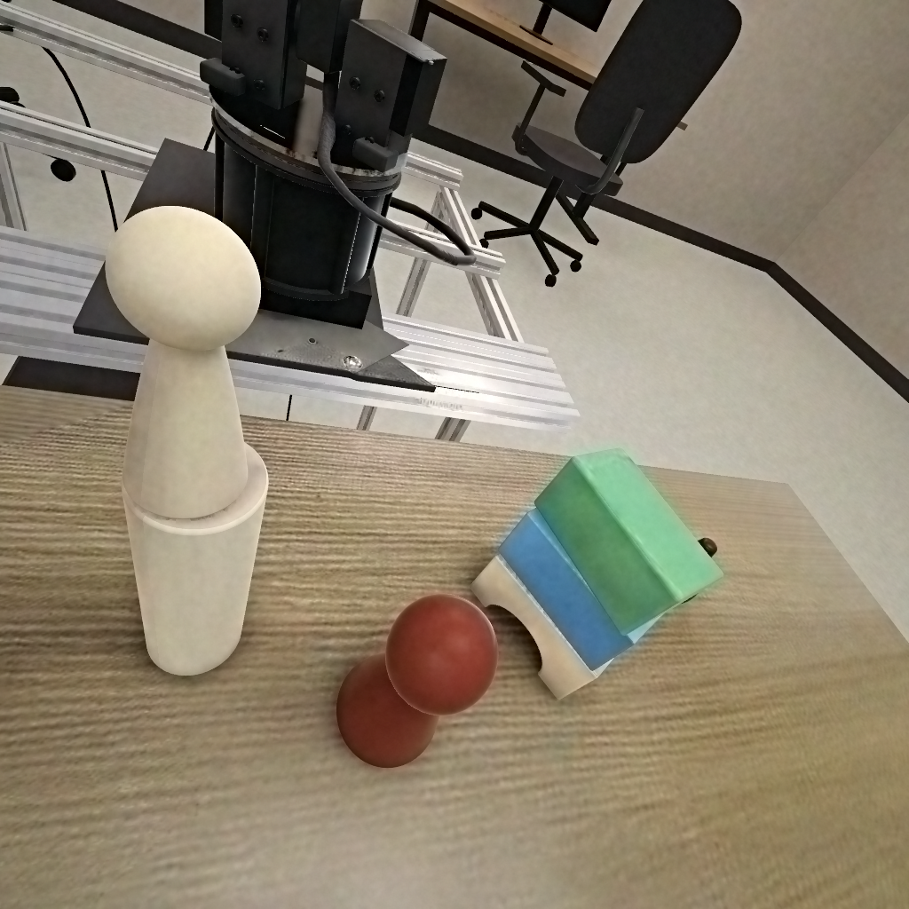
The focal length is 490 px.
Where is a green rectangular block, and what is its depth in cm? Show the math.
Position in the image: (651, 578)
Edge pixels: (574, 456), (673, 607)
Apparent span = √((673 - 574)² + (607 - 456)²) = 181 px
Real span ≈ 5.7 cm
Depth = focal length × real span / apparent span = 490 × 5.7 / 181 = 15.4 cm
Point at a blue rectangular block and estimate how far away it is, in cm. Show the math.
Position in the image: (537, 560)
Edge pixels: (505, 539), (631, 646)
Apparent span = √((631 - 505)² + (646 - 539)²) = 165 px
Real span ≈ 6.0 cm
Depth = focal length × real span / apparent span = 490 × 6.0 / 165 = 17.8 cm
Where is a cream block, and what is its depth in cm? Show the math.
Position in the image: (564, 667)
Edge pixels: (475, 578), (590, 682)
Apparent span = √((590 - 475)² + (682 - 578)²) = 155 px
Real span ≈ 6.1 cm
Depth = focal length × real span / apparent span = 490 × 6.1 / 155 = 19.3 cm
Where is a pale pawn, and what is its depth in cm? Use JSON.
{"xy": [206, 280], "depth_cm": 6.8}
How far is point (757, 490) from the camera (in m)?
0.38
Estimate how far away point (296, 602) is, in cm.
19.0
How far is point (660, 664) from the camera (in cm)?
23.7
